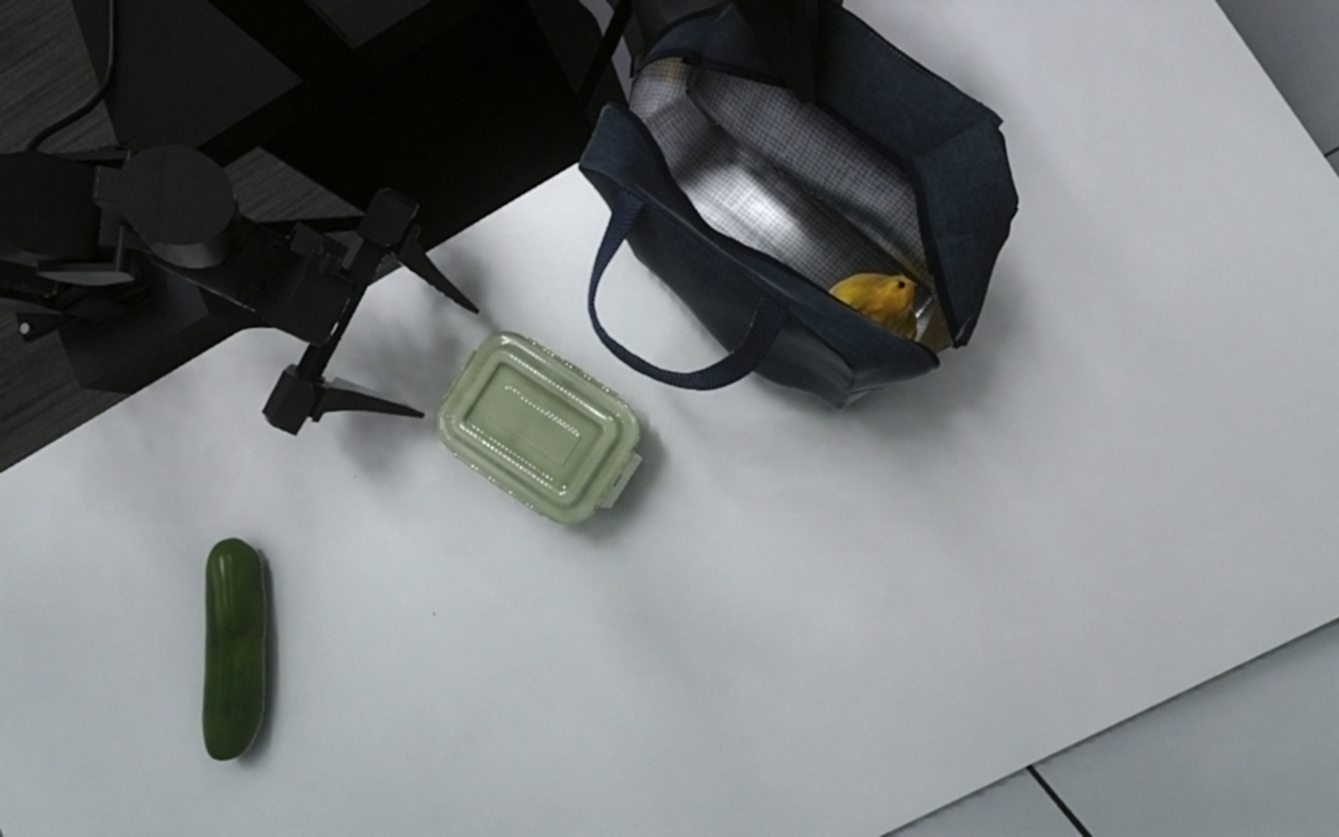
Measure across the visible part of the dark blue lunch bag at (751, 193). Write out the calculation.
Physical size ~ 25.3 cm
Edges: (580, 171), (1010, 227)
Size in the image = sqrt((1010 - 580)**2 + (227 - 171)**2) = 434 px
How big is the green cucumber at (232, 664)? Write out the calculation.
Physical size ~ 17.4 cm
Edges: (231, 759), (235, 537)
Size in the image = sqrt((235 - 231)**2 + (759 - 537)**2) = 222 px
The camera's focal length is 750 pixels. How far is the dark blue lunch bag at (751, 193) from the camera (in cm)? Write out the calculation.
Distance = focal length * physical size / size in the image = 750 * 25.3 / 434 = 43.7 cm
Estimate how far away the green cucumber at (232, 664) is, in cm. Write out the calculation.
Distance = focal length * physical size / size in the image = 750 * 17.4 / 222 = 58.8 cm
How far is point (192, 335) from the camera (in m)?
0.677
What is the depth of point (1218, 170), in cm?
54.8
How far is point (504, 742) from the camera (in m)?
0.592
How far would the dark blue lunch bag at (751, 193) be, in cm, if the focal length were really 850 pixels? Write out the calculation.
Distance = focal length * physical size / size in the image = 850 * 25.3 / 434 = 49.6 cm
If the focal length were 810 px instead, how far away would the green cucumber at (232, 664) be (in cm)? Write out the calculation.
Distance = focal length * physical size / size in the image = 810 * 17.4 / 222 = 63.5 cm
